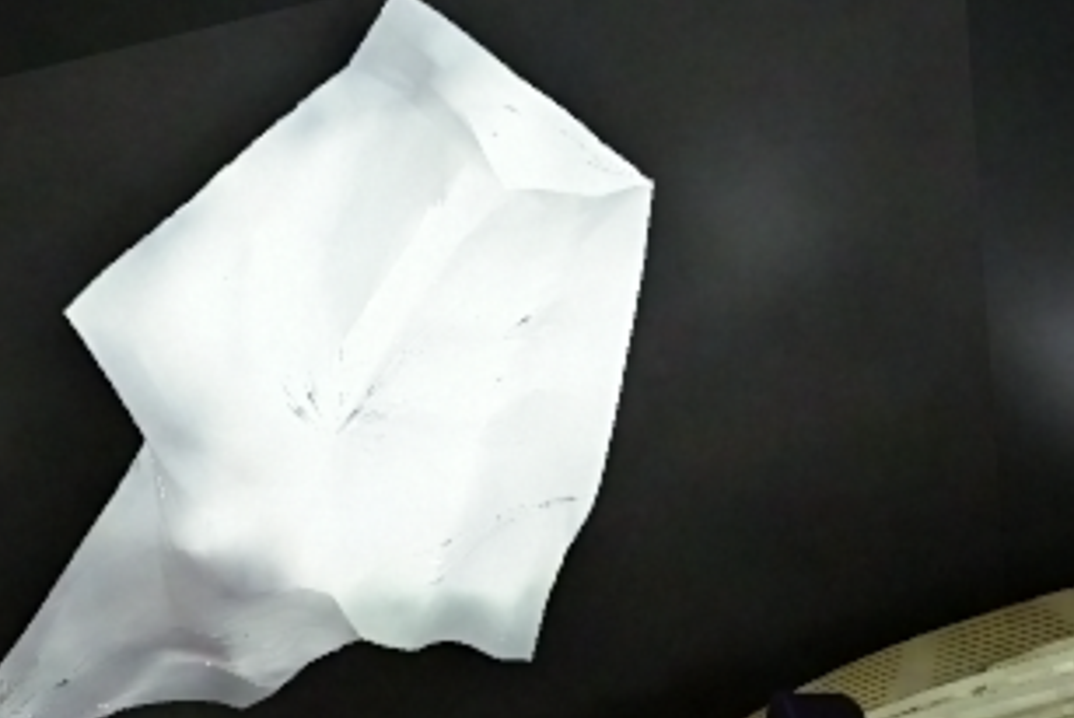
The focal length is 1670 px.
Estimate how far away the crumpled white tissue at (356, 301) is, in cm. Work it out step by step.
Physical size: about 9.4 cm
Opposite edges: (253, 703), (432, 7)
Size in pixels = sqrt((432 - 253)^2 + (703 - 7)^2) = 719 px
Distance from the camera = focal length * physical size / size in pixels = 1670 * 9.4 / 719 = 21.8 cm
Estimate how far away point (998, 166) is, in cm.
21.3
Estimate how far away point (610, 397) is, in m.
0.224
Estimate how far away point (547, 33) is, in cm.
20.5
